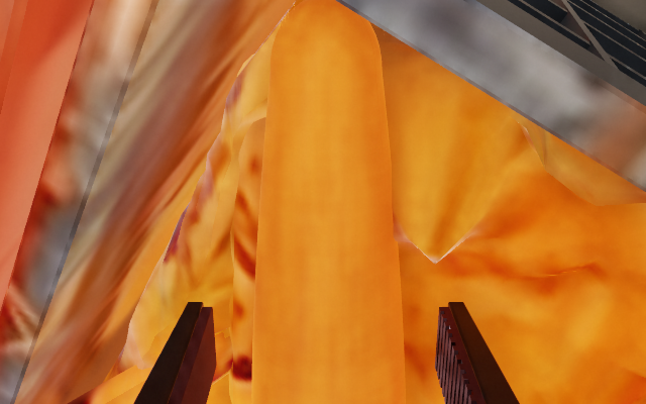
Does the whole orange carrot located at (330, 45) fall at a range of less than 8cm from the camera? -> no
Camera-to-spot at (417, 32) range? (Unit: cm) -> The depth is 12.3cm.
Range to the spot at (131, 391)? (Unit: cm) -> I'd say 26.2cm.
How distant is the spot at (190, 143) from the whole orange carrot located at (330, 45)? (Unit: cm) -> Roughly 8.8cm in a straight line.
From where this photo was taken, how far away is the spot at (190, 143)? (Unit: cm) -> It's roughly 23.0cm from the lens.
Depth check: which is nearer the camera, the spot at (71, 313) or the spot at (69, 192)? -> Closer: the spot at (69, 192)
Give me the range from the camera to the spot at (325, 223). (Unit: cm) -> Maybe 17.1cm.
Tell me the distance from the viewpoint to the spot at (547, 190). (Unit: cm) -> The depth is 17.3cm.
